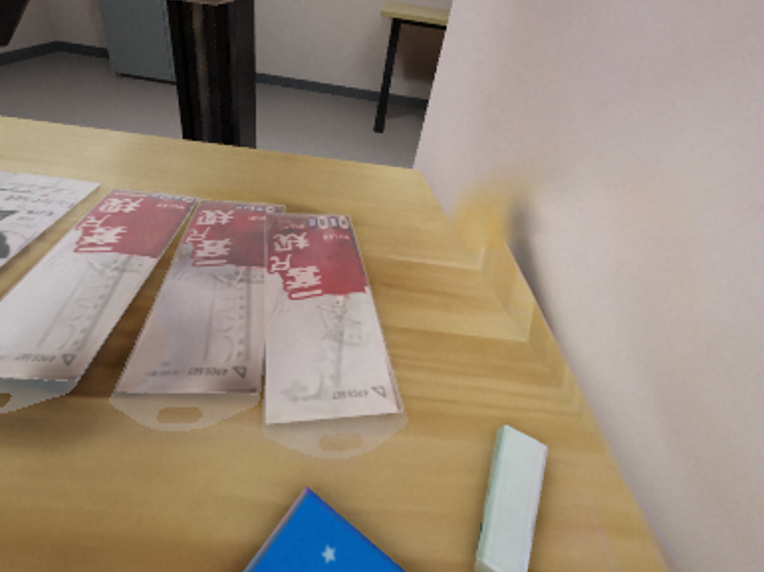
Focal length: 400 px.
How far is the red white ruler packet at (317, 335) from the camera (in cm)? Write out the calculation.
Physical size ~ 8.2 cm
Edges: (264, 335), (382, 335)
Size in the image = 382 - 264 = 118 px
Depth = focal length * physical size / size in the image = 400 * 8.2 / 118 = 27.8 cm
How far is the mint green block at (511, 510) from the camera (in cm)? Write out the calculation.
Physical size ~ 2.5 cm
Edges: (484, 506), (535, 515)
Size in the image = sqrt((535 - 484)**2 + (515 - 506)**2) = 52 px
Depth = focal length * physical size / size in the image = 400 * 2.5 / 52 = 19.2 cm
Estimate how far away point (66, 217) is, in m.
0.352
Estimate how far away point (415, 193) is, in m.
0.472
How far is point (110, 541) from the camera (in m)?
0.173
